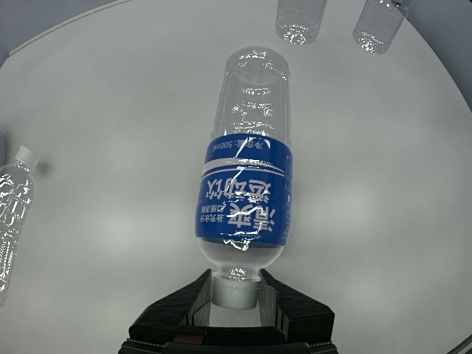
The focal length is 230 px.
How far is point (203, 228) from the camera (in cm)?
13.1
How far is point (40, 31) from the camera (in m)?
0.376
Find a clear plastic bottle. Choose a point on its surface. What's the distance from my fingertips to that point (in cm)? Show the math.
Where the fingertips would meet: pixel (236, 286), depth: about 15.2 cm
Clear plastic bottle: pixel (255, 149), depth: about 13.8 cm
Ahead = object depth - fingertip depth = 13.8 - 15.2 = -1.4 cm
Right of the fingertips: about 1.2 cm
Down from the fingertips: about -9.6 cm
Distance = sqrt(ahead^2 + right^2 + down^2) = sqrt((-1.4)^2 + 1.2^2 + (-9.6)^2) = 9.8 cm
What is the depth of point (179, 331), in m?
0.069
